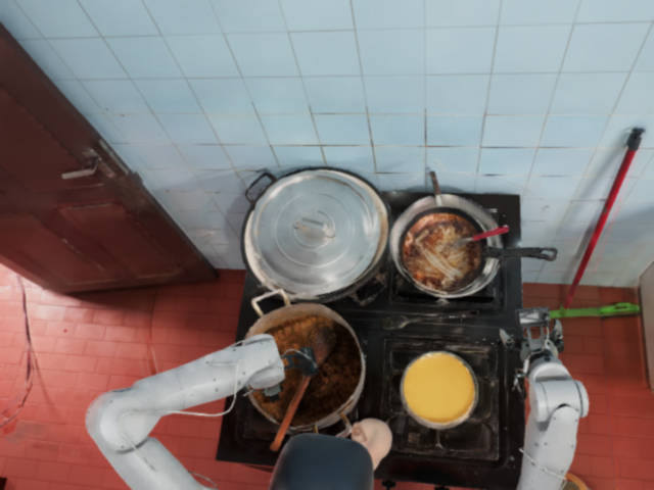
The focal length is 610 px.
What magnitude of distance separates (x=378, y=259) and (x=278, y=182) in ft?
1.300

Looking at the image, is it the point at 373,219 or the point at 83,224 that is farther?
the point at 83,224

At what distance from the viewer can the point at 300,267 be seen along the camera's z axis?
5.696 feet

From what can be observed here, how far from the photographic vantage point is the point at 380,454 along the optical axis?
5.104 ft

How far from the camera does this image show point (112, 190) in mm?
2023

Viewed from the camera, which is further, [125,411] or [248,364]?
[248,364]

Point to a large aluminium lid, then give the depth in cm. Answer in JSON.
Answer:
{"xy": [332, 223], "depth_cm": 176.9}

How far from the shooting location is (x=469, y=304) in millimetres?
1732

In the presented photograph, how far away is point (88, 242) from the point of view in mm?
2388

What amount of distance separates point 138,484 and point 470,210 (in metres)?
1.103

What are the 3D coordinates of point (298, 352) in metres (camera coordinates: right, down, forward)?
(-0.067, 0.259, 1.458)

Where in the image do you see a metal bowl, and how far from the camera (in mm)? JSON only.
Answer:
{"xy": [410, 214], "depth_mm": 1723}

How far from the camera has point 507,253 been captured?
158.4 cm

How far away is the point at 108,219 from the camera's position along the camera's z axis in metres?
2.207

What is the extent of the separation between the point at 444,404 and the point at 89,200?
4.429ft

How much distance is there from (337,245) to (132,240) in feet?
3.306

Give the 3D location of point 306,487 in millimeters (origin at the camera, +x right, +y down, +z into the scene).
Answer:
(-29, 336, 841)

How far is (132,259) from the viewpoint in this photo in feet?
8.343

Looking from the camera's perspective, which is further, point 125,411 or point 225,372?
point 225,372

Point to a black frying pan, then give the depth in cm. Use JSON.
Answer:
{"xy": [416, 241], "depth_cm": 167.4}
